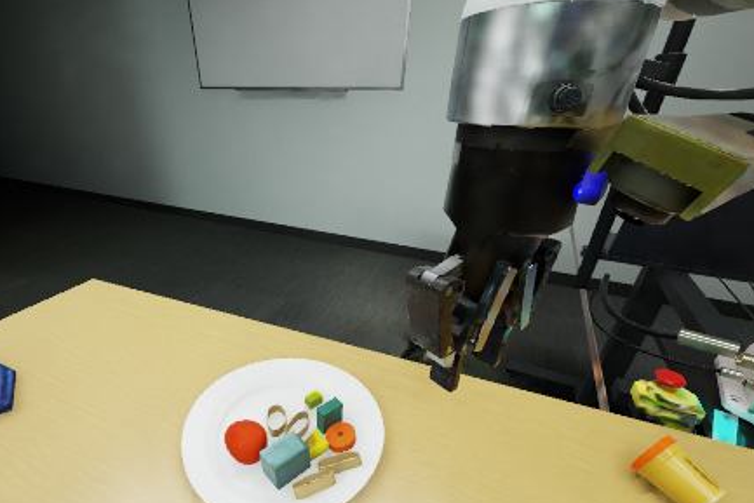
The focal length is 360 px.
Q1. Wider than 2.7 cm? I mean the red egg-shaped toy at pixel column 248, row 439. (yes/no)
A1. yes

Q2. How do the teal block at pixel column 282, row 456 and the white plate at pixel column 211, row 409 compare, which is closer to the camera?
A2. teal block

